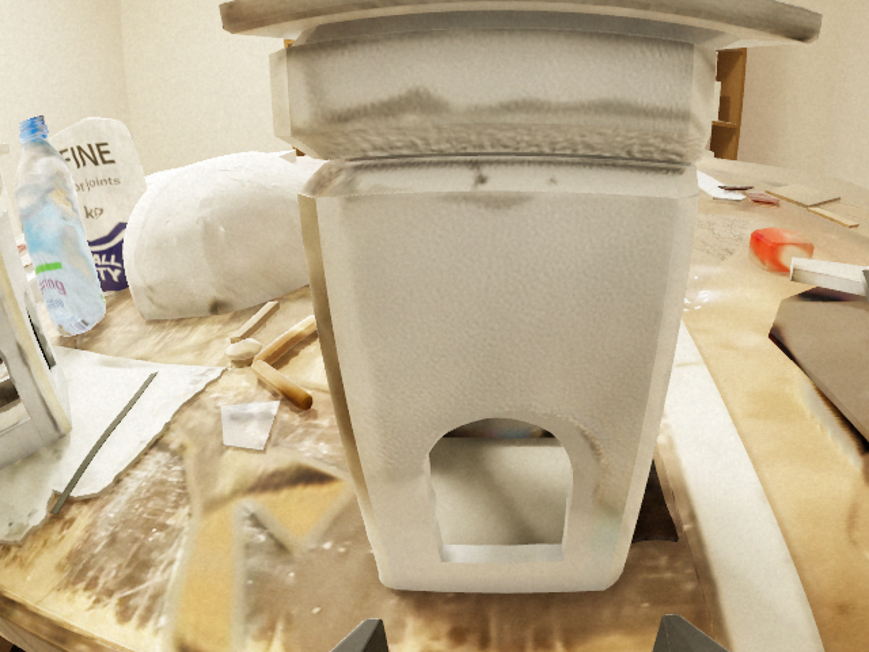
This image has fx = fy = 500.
Query: From the jaws, how far left or right is the thin dark strip at (65, 495)?
Result: 25.8 cm left.
Query: Do I correct left or right to get aligned with the surface at (581, 383)?
Result: Right.
Query: Operator question: how far should I jog the arm left/right and up/down to center on the surface at (539, 364)?
Result: 0.6 cm right / 3.6 cm up.
Query: Would you say the white dome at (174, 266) is left or right of the gripper?
Result: Left.
Query: Along the tool's up/down axis, how far is the white dome from the gripper's pointing line?
Result: 4.9 cm up.
Query: how far is the surface at (581, 383) off the gripper line vertically in the hand cam
Result: 3.0 cm up.
